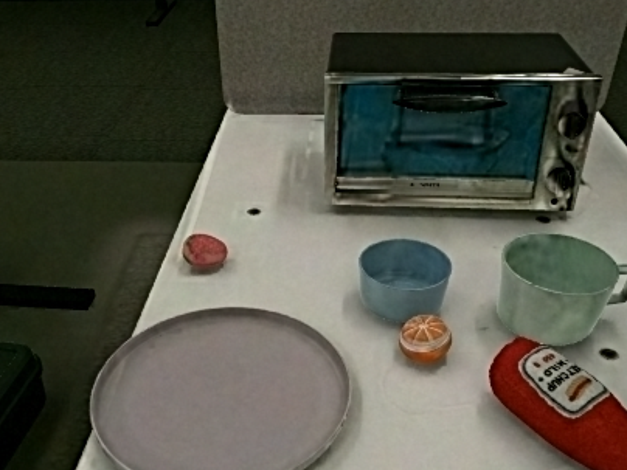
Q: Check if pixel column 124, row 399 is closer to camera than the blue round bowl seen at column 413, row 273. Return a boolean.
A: True
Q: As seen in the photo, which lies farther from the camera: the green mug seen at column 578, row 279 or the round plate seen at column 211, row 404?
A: The green mug.
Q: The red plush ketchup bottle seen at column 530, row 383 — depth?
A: 624 mm.
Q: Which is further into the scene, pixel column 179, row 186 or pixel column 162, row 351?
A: Pixel column 179, row 186.
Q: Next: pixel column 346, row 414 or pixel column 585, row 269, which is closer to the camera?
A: Pixel column 346, row 414.
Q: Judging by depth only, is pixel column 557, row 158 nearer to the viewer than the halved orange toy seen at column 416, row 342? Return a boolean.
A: False
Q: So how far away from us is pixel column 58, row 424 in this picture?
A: 1395 mm.
